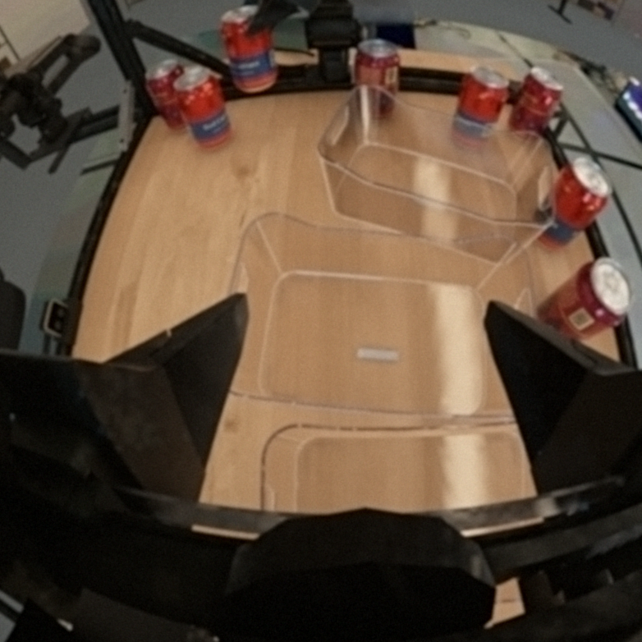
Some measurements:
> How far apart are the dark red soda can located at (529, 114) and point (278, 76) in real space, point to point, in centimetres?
44.4 centimetres
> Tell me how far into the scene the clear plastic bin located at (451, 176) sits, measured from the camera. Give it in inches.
16.2 inches
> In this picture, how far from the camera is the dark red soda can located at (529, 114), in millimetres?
383 millimetres
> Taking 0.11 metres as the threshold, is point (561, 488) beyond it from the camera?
no
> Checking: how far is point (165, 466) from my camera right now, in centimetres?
6.2 centimetres
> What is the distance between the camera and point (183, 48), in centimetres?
39.9 centimetres
